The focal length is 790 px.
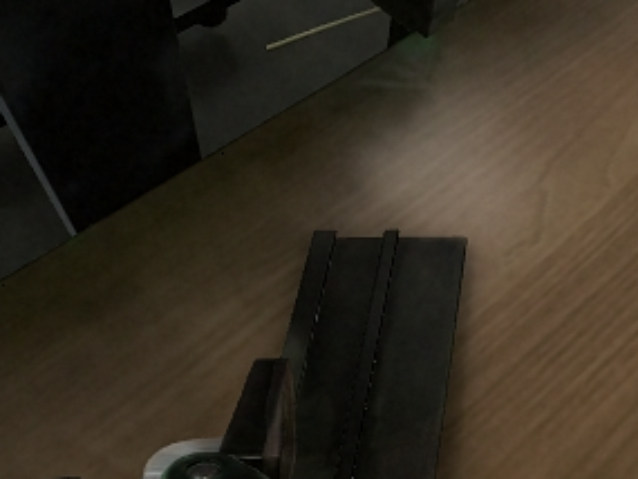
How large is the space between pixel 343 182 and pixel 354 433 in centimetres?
11.0

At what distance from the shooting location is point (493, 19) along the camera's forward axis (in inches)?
14.95

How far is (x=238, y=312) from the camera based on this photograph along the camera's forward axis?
30.8 cm

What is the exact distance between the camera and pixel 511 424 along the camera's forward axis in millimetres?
290

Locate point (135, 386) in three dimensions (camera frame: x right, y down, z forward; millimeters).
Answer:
(-67, 54, 295)

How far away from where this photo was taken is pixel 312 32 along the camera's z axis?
1.141 meters

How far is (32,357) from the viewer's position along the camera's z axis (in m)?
0.299

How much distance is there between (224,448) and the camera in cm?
12.1

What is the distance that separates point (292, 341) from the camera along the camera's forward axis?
0.971 ft

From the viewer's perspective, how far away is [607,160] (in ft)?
1.131

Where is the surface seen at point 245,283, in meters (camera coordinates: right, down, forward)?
(-0.029, 0.017, 0.314)

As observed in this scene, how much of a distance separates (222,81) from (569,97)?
795mm

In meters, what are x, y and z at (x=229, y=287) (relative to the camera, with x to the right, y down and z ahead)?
(-0.035, 0.019, 0.313)

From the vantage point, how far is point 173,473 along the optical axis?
11.1 cm
